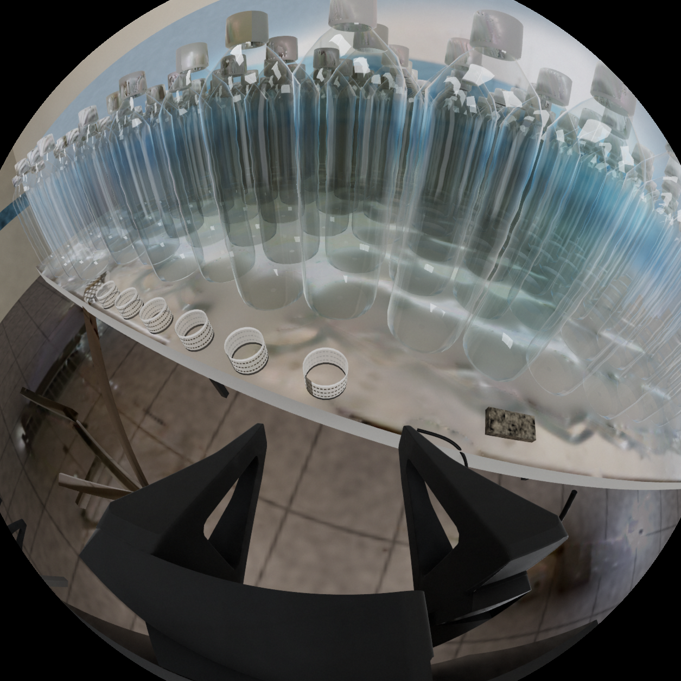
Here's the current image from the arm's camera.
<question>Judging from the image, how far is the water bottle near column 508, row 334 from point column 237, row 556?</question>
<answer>The distance of the water bottle near column 508, row 334 from point column 237, row 556 is about 8.0 inches.</answer>
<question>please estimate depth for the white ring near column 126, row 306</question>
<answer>Judging by eye, the white ring near column 126, row 306 is 8.8 inches from the camera.</answer>
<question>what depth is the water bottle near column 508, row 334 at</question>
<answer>From where the picture was taken, the water bottle near column 508, row 334 is about 6.4 inches away.</answer>
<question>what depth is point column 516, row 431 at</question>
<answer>Measured from the camera, point column 516, row 431 is 6.5 inches away.</answer>
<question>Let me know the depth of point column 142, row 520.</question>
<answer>From the lens, point column 142, row 520 is about 1.4 inches away.</answer>
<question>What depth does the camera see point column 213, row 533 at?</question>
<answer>From the viewpoint of this photo, point column 213, row 533 is 2.9 inches away.</answer>
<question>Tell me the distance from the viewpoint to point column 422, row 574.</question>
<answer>From the lens, point column 422, row 574 is about 2.5 inches away.</answer>
